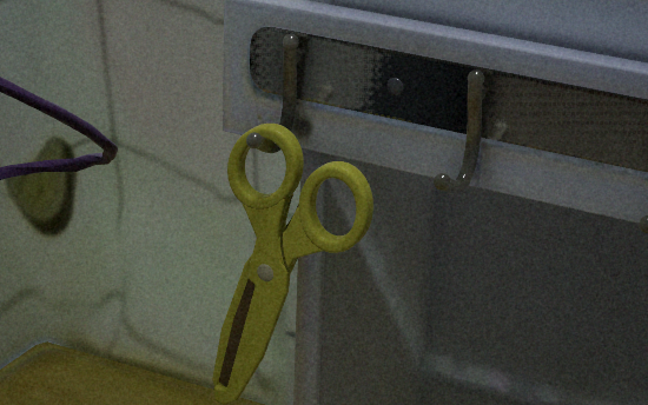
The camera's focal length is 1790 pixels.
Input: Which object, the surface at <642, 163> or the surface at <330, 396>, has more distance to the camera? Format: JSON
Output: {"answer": "surface at <330, 396>"}
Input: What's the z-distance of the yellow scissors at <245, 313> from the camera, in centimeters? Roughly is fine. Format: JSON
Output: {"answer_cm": 74}
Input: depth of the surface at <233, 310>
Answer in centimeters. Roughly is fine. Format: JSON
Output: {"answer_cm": 74}
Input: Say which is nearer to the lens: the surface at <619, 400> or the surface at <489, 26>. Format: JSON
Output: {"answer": "surface at <489, 26>"}
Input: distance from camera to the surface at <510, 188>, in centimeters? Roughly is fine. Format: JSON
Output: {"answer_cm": 69}
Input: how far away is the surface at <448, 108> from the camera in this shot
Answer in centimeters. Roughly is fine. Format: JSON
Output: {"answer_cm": 68}
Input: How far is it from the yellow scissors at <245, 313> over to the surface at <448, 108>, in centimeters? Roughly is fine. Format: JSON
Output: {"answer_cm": 13}
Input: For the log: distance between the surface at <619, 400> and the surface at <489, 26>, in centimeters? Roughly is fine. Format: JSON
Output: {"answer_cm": 25}
